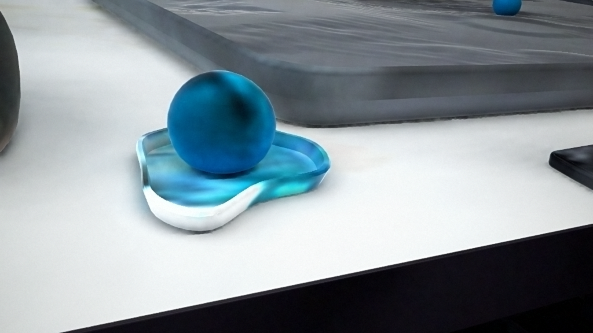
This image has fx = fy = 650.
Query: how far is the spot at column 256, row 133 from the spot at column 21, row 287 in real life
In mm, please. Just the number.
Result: 86
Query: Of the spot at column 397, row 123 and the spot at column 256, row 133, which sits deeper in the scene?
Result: spot at column 397, row 123
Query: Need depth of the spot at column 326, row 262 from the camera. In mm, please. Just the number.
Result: 170
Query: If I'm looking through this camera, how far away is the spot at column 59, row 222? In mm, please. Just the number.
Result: 178
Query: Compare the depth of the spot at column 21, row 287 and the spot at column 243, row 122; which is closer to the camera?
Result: spot at column 21, row 287
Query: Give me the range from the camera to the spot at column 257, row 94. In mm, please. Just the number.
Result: 208
